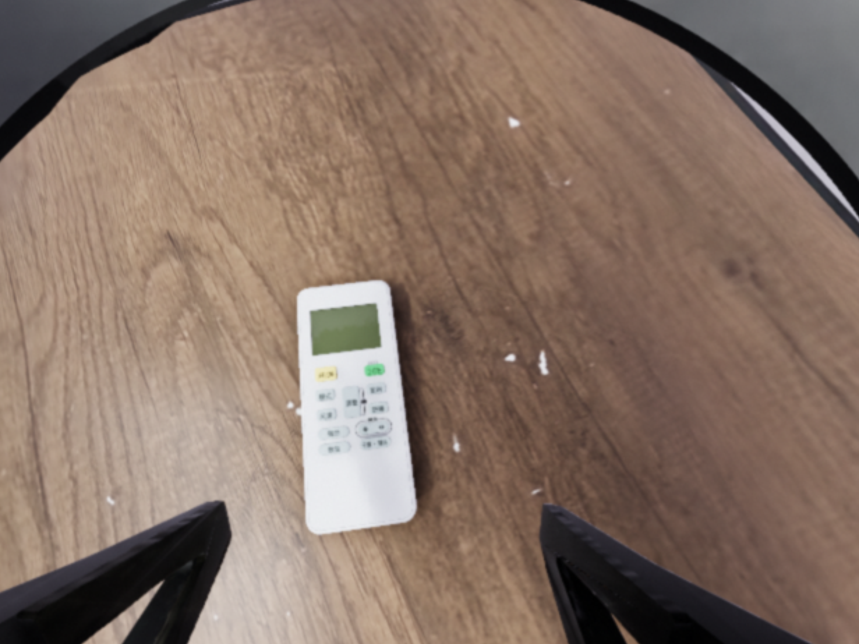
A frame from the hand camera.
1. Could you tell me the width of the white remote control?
5.4 cm.
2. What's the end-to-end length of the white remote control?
12.8 cm.
